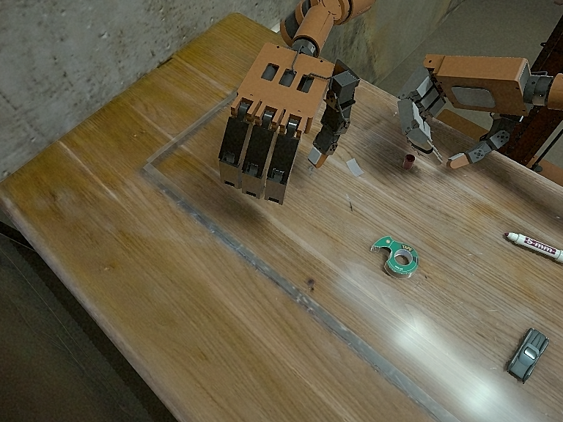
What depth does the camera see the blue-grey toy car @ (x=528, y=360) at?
around 22.7 inches

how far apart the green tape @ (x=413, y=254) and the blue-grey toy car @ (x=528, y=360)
around 8.7 inches

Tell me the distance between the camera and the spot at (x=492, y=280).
around 25.7 inches

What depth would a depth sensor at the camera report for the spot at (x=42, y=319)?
around 25.9 inches

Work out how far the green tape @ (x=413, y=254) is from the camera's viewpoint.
around 26.0 inches

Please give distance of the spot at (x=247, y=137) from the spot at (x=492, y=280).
around 18.3 inches

